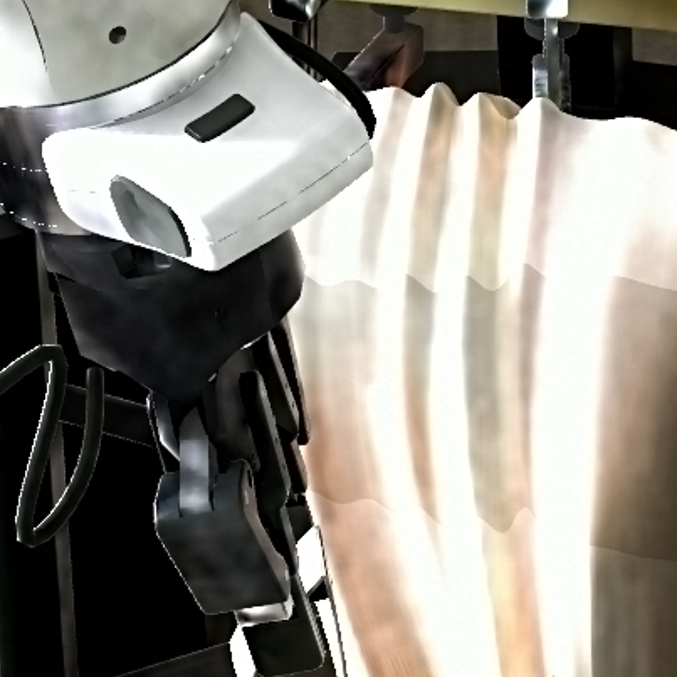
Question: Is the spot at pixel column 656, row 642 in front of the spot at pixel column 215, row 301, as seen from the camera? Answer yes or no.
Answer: No

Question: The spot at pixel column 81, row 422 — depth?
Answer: The spot at pixel column 81, row 422 is at a depth of 1.84 m.

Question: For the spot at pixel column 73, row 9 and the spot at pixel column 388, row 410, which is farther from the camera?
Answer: In this photo, of the spot at pixel column 73, row 9 and the spot at pixel column 388, row 410, the more distant one is the spot at pixel column 388, row 410.

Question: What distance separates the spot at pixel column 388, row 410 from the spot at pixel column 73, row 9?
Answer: From the spot at pixel column 388, row 410 to the spot at pixel column 73, row 9 it is 0.36 m.

